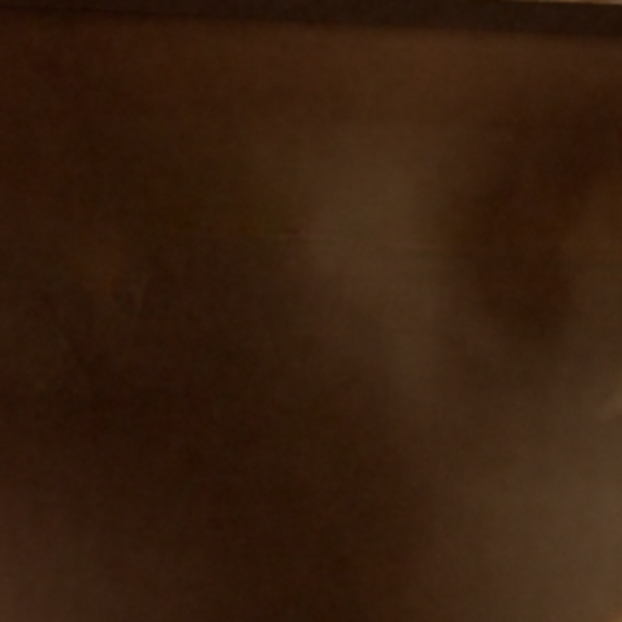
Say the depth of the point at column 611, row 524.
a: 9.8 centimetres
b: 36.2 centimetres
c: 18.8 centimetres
b
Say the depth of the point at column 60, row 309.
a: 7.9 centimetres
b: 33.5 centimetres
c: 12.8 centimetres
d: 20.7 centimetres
b
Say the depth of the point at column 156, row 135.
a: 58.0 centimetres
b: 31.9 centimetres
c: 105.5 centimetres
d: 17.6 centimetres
b
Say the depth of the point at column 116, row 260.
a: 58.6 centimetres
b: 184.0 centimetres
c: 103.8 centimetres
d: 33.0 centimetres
d
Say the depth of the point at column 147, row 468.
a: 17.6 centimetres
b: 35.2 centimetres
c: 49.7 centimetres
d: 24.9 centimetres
b
